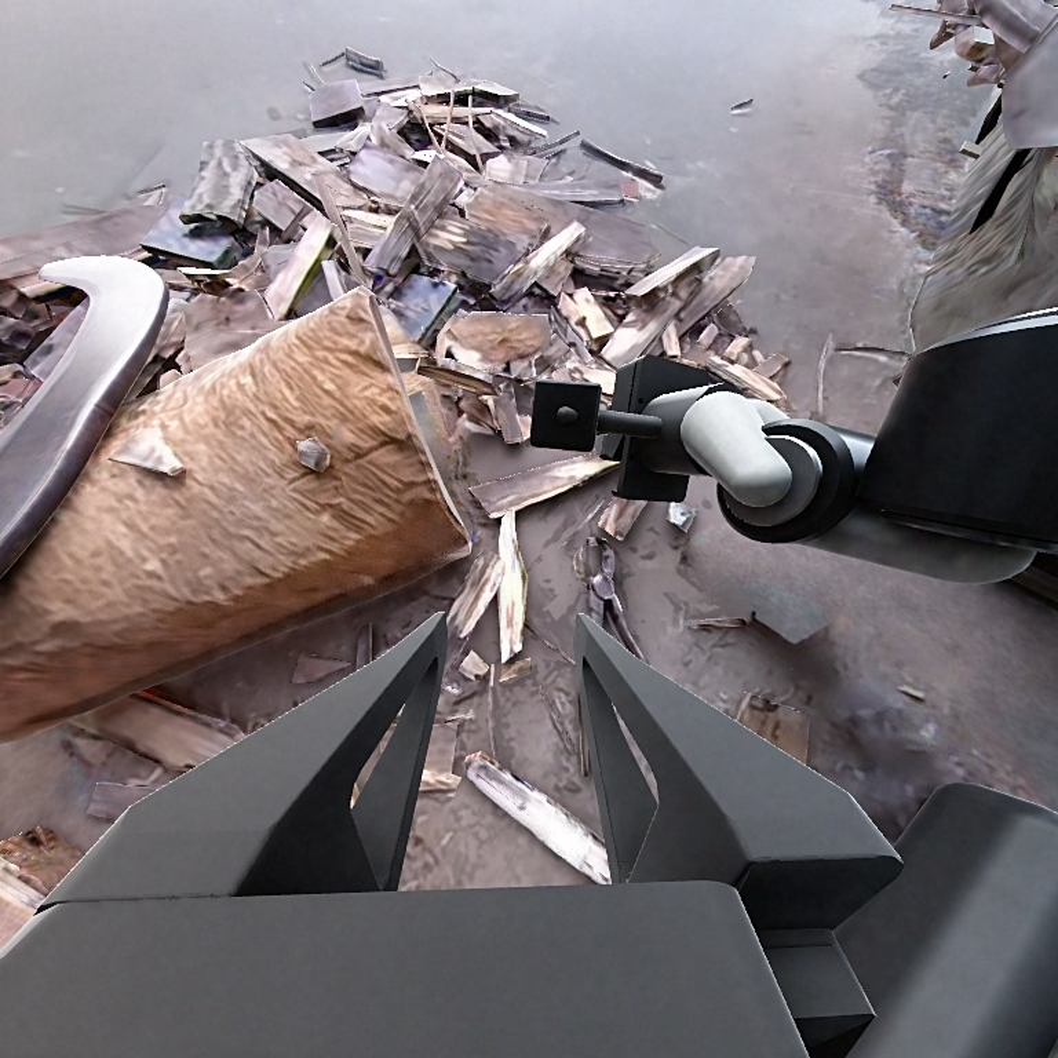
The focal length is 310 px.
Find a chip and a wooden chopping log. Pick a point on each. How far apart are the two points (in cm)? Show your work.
Chip: pixel (148, 451), depth ≈ 17.3 cm
Wooden chopping log: pixel (201, 579), depth ≈ 17.0 cm
Offset across the image ≈ 7.7 cm
Depth offset = 17.3 - 17.0 = 0.3 cm
Straight-line distance = √(offset across the image² + depth offset²) = √(7.7² + 0.3²) = 7.7 cm
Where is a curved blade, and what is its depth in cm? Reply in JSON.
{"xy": [105, 347], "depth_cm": 19.3}
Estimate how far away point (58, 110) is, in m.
0.487
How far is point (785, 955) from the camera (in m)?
0.041
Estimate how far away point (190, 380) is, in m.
0.203
